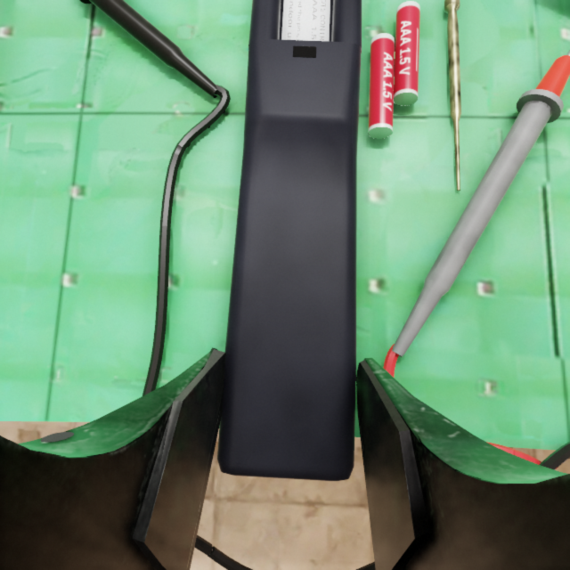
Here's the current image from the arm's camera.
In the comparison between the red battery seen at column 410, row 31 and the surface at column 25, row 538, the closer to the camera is the surface at column 25, row 538.
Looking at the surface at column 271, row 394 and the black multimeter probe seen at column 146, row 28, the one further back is the black multimeter probe seen at column 146, row 28.
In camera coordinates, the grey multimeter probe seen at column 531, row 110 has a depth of 17 cm.
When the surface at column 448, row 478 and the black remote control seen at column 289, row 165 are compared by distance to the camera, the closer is the surface at column 448, row 478.
